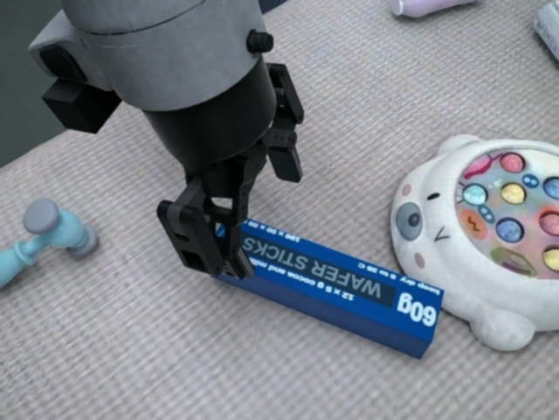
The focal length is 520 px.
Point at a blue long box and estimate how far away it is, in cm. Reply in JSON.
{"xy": [350, 300], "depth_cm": 43.1}
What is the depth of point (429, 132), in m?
0.585
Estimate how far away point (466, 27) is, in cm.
67.3
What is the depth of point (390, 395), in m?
0.438
